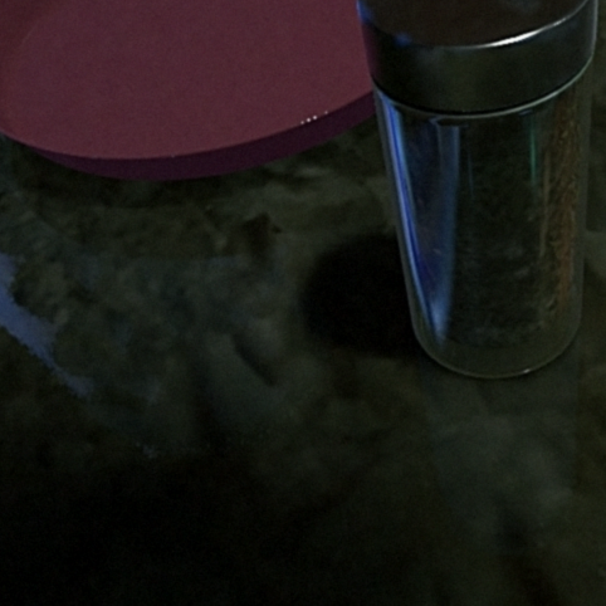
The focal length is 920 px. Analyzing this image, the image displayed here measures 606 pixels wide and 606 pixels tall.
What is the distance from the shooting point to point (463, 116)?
166 millimetres

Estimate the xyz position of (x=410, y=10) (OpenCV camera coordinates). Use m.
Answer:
(0.020, -0.052, 0.167)

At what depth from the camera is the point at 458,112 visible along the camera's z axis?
0.17m

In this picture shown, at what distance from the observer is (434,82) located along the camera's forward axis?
0.16m

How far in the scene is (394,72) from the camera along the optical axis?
168mm

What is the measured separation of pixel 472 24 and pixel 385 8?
0.02 m

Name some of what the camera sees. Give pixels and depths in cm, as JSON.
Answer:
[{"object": "pink plate", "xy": [225, 59], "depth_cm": 33.8}, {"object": "small shaker", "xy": [498, 201], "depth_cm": 18.0}]

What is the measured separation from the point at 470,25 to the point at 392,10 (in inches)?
0.62

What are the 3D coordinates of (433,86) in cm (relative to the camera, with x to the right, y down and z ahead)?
(2.3, -3.8, 16.4)

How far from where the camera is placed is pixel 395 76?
16.8cm

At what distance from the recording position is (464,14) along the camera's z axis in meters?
0.16

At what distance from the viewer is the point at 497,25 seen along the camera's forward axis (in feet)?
0.52

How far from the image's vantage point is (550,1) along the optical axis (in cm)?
16.1
